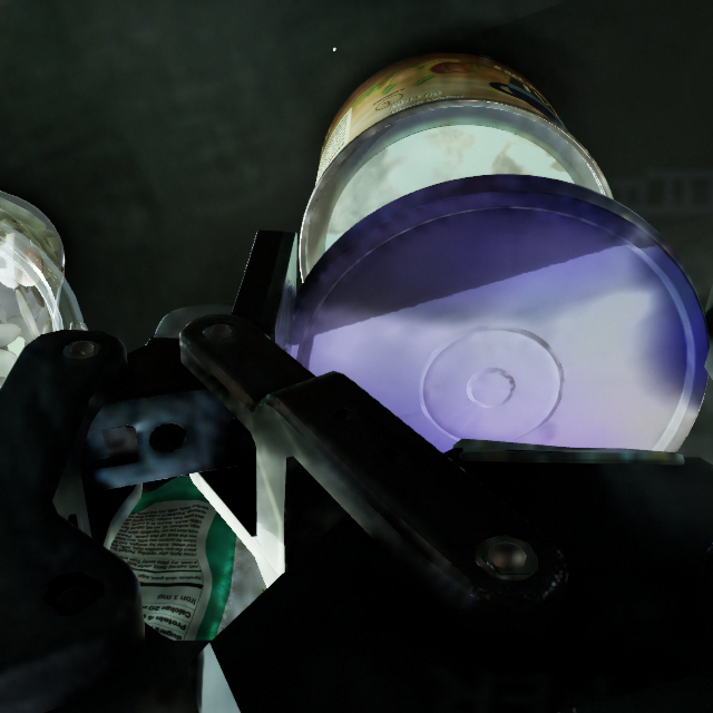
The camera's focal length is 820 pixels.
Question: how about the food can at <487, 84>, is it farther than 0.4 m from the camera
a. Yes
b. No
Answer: b.

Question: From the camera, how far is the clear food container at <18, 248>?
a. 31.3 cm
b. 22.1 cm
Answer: b.

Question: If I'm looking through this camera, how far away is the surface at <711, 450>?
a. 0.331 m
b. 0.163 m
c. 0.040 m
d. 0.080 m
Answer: a.

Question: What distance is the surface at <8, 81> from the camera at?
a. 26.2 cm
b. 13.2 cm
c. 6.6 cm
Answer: a.

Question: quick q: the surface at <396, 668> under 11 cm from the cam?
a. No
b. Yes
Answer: b.

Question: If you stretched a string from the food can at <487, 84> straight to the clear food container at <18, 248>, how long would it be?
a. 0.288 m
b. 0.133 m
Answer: b.

